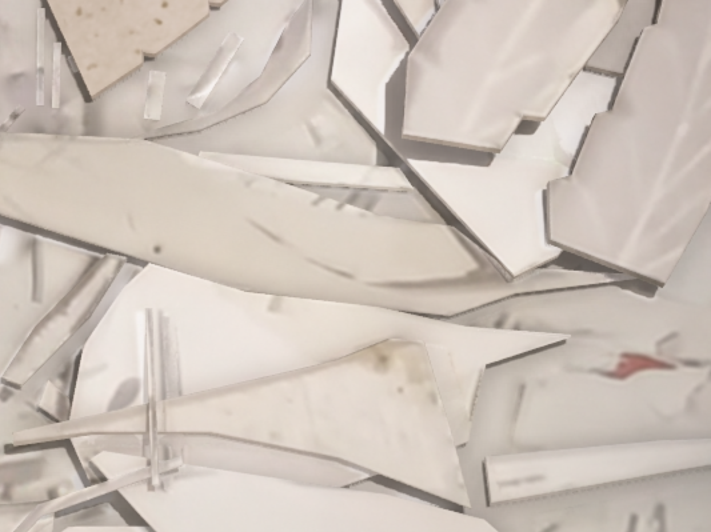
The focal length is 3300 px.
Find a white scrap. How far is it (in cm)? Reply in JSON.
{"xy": [48, 335], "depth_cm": 140.5}
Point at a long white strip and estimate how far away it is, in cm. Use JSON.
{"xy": [531, 471], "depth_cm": 140.3}
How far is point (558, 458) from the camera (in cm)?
140.4
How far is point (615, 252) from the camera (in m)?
1.397
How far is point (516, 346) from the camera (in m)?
1.406
